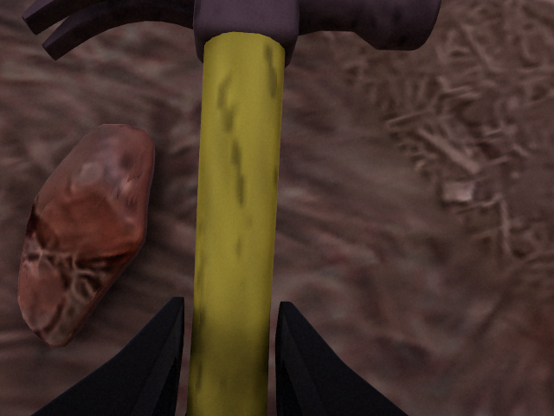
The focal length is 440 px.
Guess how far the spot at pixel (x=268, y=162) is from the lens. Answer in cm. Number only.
10.9
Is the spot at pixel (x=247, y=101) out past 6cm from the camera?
yes
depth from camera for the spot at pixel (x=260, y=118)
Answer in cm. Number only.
11.0
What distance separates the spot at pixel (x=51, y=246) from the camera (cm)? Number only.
21.2
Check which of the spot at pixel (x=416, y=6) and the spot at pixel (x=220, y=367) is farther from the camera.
spot at pixel (x=416, y=6)
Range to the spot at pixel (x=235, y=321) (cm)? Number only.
10.1
